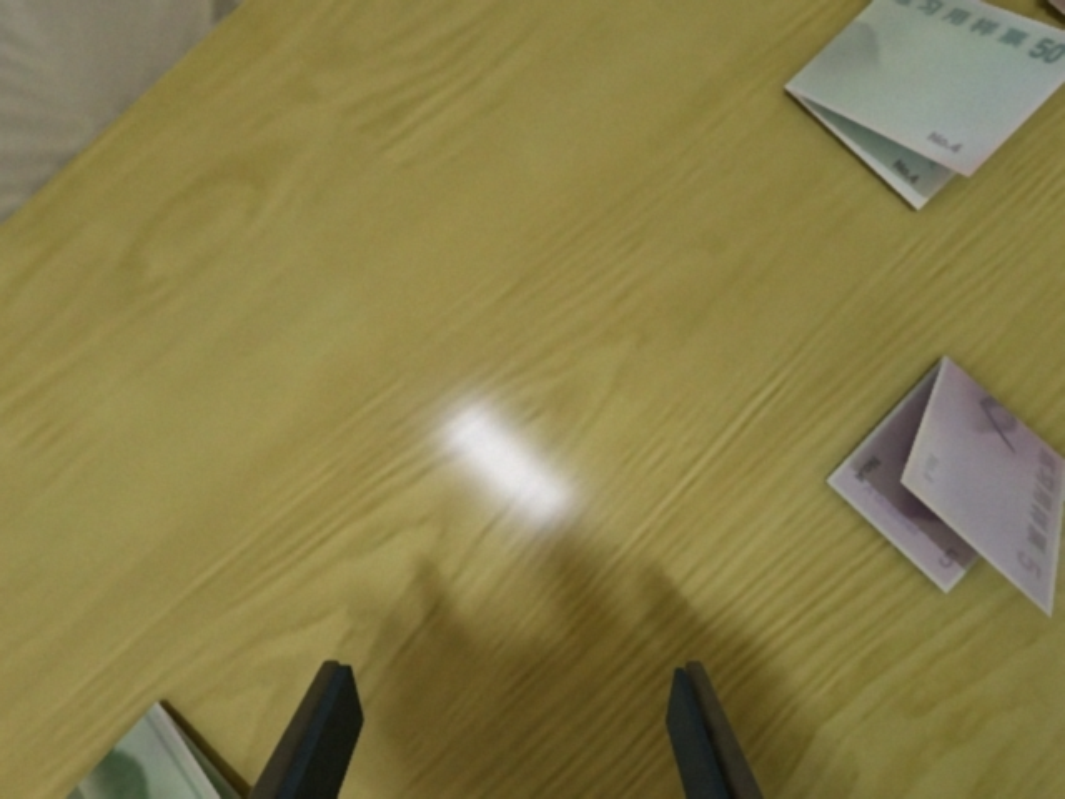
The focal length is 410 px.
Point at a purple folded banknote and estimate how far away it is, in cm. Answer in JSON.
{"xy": [947, 495], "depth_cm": 12.9}
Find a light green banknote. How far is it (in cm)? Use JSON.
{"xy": [879, 89], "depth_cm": 15.5}
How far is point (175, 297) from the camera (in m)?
0.168
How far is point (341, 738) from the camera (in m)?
0.093
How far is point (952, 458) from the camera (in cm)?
13.6
